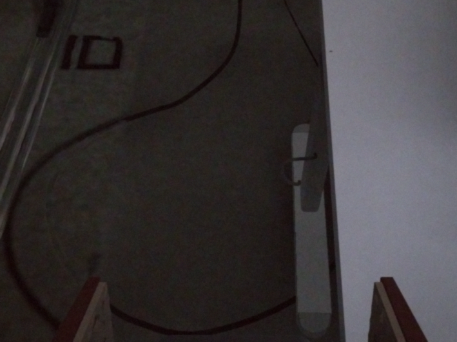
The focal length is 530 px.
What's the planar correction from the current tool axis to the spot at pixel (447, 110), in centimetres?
right by 16.4 centimetres, down by 2.3 centimetres
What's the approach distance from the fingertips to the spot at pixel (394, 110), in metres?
0.286 metres
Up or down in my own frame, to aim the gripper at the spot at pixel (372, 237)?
down
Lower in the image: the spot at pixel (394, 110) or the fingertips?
the fingertips
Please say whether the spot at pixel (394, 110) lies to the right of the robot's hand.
yep
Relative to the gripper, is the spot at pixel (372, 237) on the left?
nope
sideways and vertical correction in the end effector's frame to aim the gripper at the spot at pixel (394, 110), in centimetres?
right by 12.1 centimetres, down by 2.3 centimetres
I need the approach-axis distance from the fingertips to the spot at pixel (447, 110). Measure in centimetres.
28.6 centimetres
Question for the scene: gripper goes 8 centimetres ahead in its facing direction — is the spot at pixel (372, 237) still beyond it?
yep
